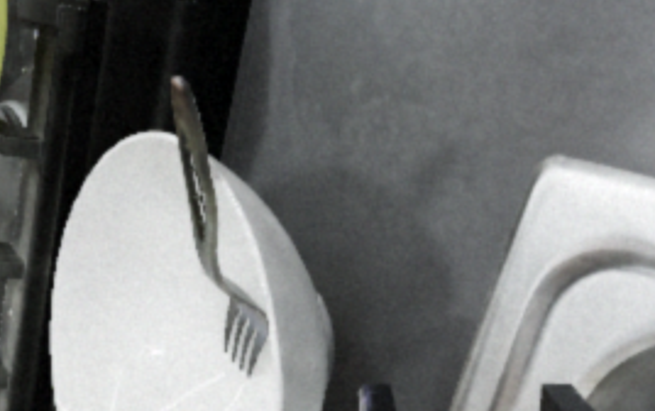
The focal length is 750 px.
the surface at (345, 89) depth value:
12.6 in
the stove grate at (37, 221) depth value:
13.8 in
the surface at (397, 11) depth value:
11.8 in
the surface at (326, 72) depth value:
13.0 in
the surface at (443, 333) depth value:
10.8 in
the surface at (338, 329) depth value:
12.5 in
